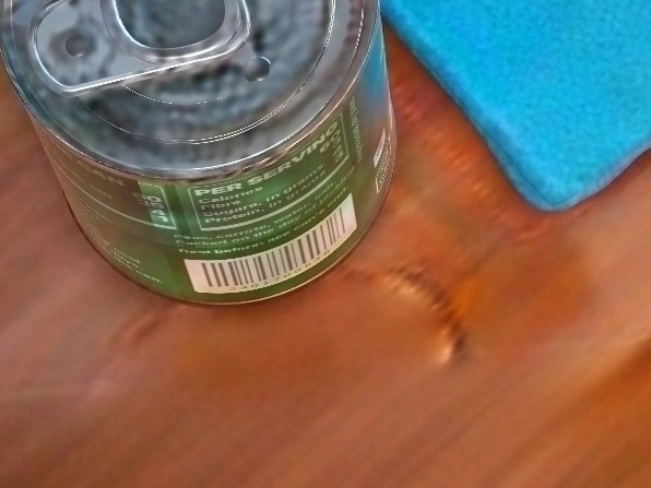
Q: Where along the depth axis is the spot at pixel (x=517, y=368), counting from the camera?
A: 58 centimeters
Q: does the spot at pixel (x=488, y=406) sit further than 100 centimeters away from the lens
A: no
Q: Report the depth value at the spot at pixel (x=45, y=164).
A: 60 centimeters
Q: I'd like the distance from the camera to the spot at pixel (x=427, y=433).
A: 58 centimeters
Q: What distance is the spot at pixel (x=211, y=263) from the camera at?
A: 56 centimeters
